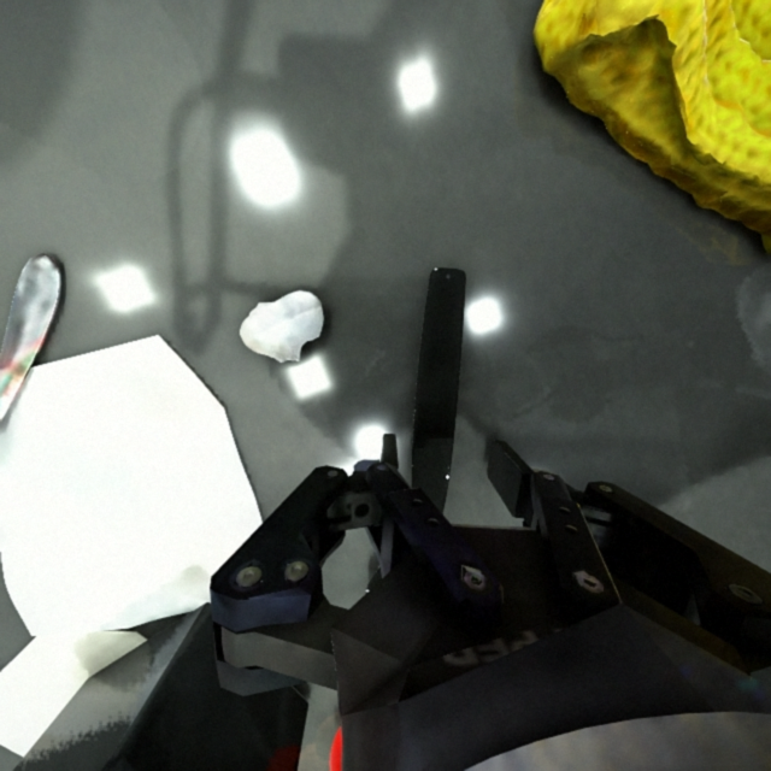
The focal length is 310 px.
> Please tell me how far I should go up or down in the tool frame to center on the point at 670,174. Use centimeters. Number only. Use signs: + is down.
-13.7
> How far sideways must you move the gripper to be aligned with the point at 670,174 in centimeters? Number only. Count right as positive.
10.3
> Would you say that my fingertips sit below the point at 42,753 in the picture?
no
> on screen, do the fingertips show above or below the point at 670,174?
below
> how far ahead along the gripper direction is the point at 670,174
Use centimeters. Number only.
0.6
